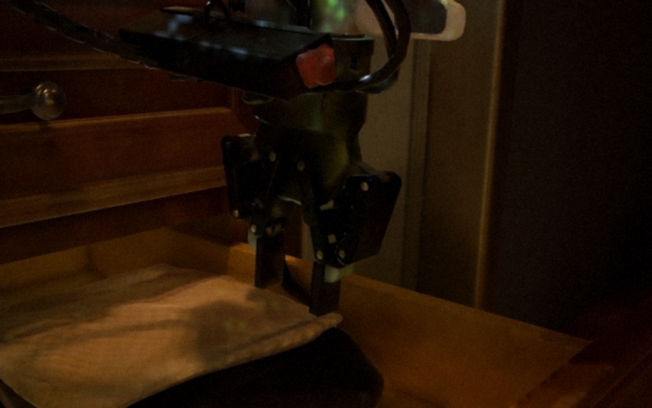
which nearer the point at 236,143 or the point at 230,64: The point at 230,64.
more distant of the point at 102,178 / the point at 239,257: The point at 239,257.
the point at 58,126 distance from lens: 18.5 in.
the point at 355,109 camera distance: 17.9 in.
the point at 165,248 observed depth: 26.4 in.
